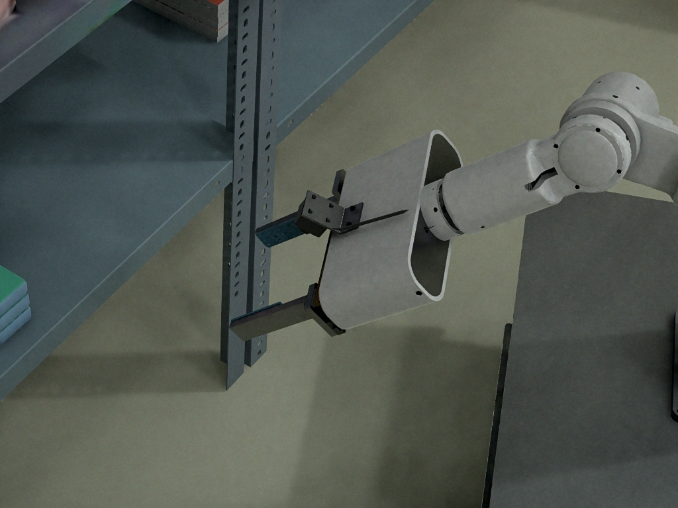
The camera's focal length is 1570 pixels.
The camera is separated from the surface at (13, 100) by 1.93 metres.
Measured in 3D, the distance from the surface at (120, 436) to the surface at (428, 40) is 0.99 metres.
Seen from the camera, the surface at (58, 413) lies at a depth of 2.16 metres.
